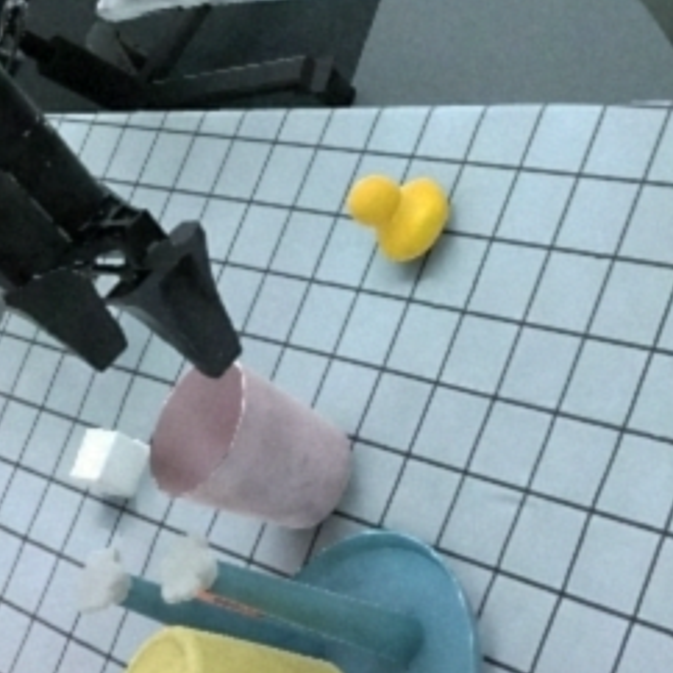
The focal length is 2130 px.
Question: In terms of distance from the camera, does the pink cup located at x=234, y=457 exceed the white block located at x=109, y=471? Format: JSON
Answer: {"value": false}

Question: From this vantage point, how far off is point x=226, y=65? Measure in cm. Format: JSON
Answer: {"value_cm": 284.0}

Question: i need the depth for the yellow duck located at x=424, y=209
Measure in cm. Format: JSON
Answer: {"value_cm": 110.7}

